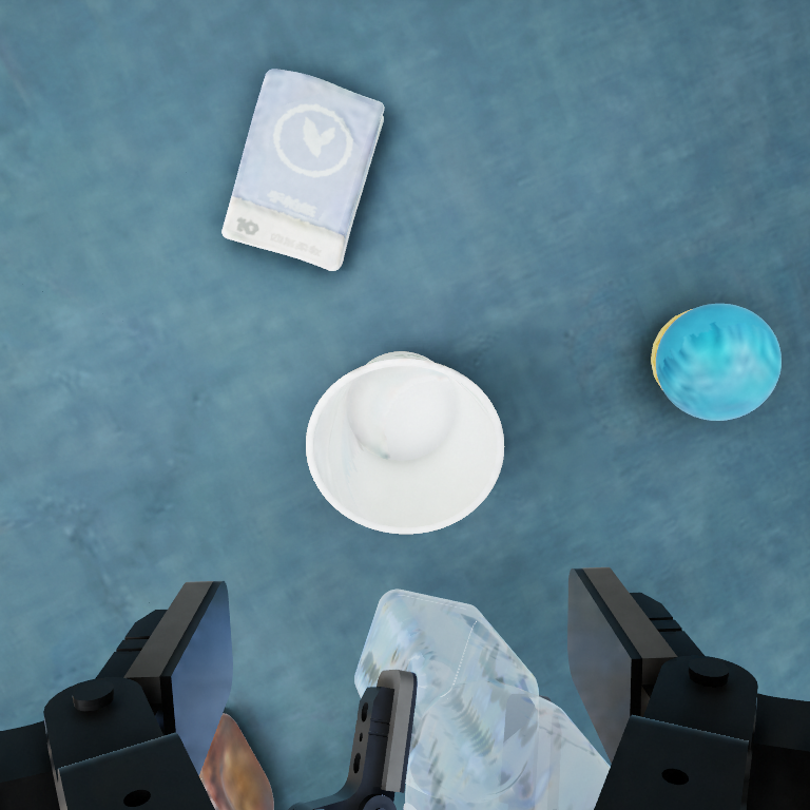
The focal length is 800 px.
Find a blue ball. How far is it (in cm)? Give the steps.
Position in the image: (711, 370)
Endpoints: (718, 303), (718, 420)
Span in pixels = 420 - 303 = 117 px
True span: about 5.0 cm
Distance = focal length * true span / span in pixels = 800 * 5.0 / 117 = 34.2 cm
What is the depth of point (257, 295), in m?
0.376
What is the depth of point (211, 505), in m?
0.393
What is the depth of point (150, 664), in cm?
11.4
